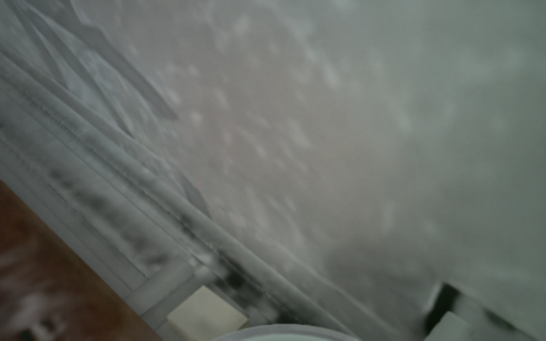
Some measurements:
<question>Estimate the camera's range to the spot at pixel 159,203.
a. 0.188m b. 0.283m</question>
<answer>b</answer>
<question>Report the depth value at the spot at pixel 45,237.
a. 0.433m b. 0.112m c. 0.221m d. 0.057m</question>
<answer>c</answer>
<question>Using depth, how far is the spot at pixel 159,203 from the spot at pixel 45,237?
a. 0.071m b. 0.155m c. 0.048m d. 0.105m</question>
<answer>a</answer>
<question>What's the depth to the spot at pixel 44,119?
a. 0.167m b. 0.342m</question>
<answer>b</answer>
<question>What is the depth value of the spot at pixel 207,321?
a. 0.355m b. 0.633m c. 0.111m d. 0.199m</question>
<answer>d</answer>
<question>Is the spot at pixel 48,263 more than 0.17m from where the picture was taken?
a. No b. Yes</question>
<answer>b</answer>
